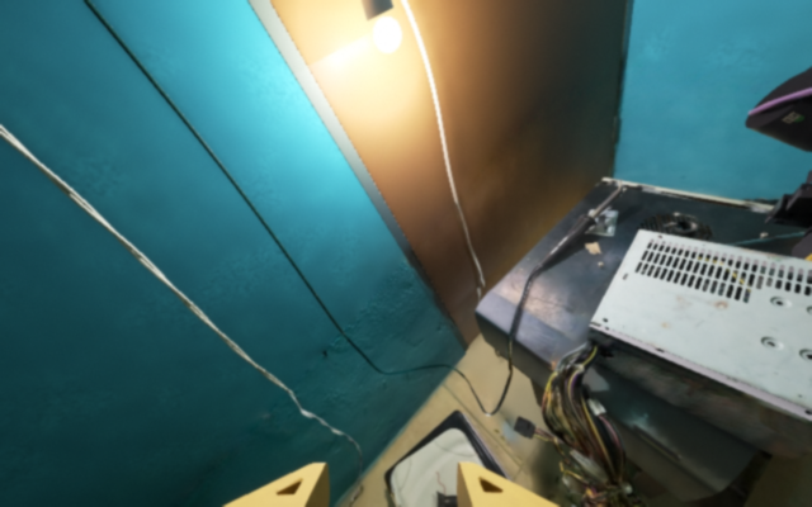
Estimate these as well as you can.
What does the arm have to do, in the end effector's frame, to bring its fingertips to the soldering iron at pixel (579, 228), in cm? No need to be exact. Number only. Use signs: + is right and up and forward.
27, 3, 35

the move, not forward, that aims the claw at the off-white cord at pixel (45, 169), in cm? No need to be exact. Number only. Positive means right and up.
-29, 10

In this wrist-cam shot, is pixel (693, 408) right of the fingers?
Yes.

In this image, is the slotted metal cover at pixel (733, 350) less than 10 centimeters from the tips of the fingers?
No.

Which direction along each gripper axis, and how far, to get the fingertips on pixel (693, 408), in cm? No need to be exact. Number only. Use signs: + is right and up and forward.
27, -11, 15

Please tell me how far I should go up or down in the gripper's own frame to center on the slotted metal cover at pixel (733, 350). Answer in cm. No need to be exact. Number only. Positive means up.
-4

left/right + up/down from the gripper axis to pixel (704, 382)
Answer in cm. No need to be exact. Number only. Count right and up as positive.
24, -7

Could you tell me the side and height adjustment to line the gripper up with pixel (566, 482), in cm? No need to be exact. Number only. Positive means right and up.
18, -23

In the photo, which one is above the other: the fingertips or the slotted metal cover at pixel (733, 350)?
The slotted metal cover at pixel (733, 350).

